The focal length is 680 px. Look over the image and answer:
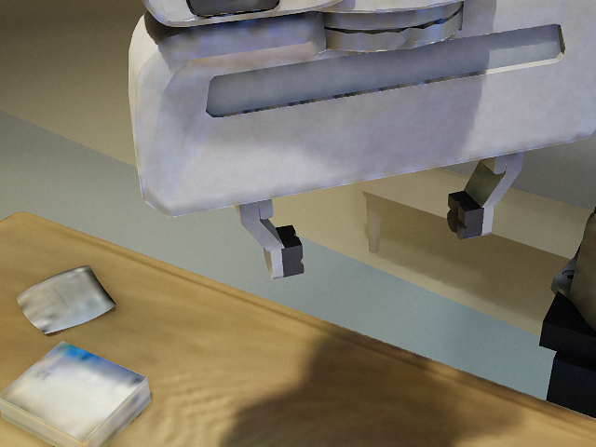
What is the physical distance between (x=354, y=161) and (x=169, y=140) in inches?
2.88

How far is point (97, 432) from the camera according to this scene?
20.11 inches

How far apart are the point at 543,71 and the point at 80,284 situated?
1.789 ft

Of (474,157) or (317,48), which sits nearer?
(317,48)

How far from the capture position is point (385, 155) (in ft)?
0.888

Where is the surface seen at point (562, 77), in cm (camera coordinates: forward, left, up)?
(27.4, -10.7, 5.9)

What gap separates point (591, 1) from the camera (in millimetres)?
260

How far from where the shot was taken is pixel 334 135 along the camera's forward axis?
261mm

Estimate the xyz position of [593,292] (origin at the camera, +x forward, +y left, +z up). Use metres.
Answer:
(0.565, -0.247, -0.058)

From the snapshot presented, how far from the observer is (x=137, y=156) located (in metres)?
0.244

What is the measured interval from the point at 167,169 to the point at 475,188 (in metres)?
0.148

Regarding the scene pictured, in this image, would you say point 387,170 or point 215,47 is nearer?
point 215,47

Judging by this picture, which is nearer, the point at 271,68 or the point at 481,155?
the point at 271,68

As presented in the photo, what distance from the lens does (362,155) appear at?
26.8cm

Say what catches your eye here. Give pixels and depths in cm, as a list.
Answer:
- silvery sachet (80, 305): 66.9 cm

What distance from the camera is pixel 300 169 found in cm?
26.4

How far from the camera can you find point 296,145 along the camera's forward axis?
25.9 centimetres

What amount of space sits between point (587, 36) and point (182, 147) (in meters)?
0.164
